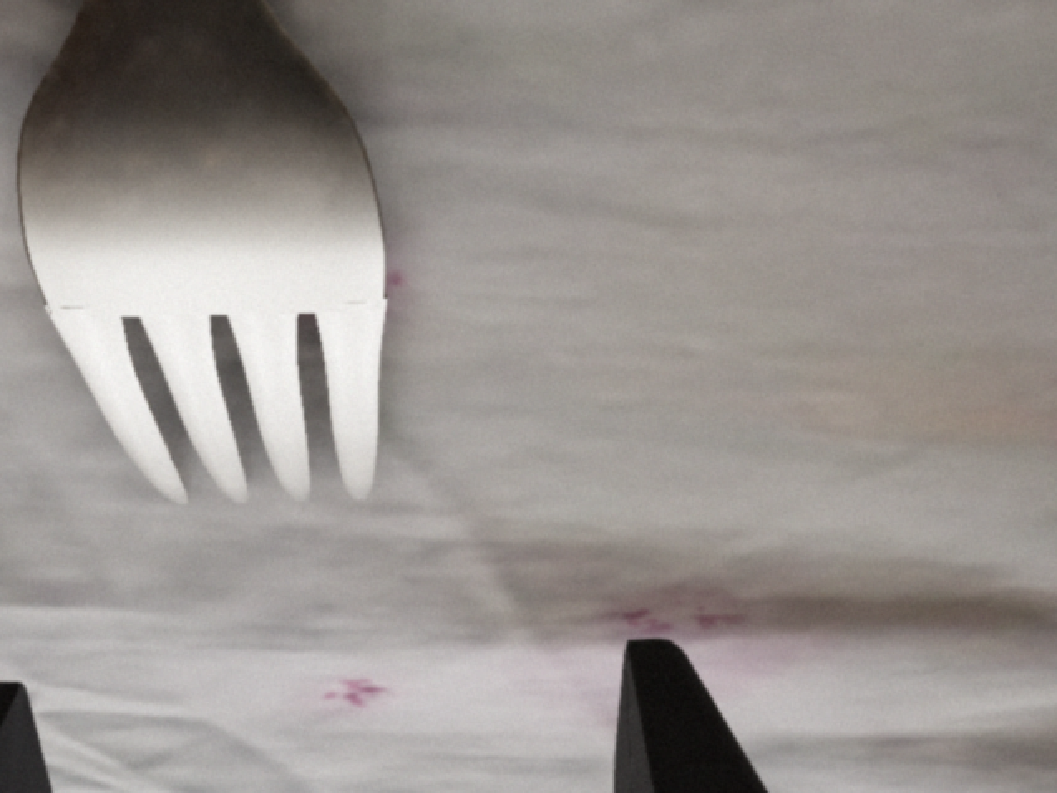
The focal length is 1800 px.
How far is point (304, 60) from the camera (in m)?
0.108
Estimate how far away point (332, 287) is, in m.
0.122
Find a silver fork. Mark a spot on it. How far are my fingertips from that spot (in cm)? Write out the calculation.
Where the fingertips would meet: pixel (328, 721), depth ≈ 11.7 cm
Silver fork: pixel (203, 98), depth ≈ 10.9 cm
Forward = object depth - fingertip depth = 10.9 - 11.7 = -0.8 cm
Right of the fingertips ≈ -0.7 cm
Down from the fingertips ≈ -3.9 cm
Total distance = √(forward² + right² + down²) = √((-0.8)² + (-0.7)² + (-3.9)²) = 4.0 cm
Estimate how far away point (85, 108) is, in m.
0.110
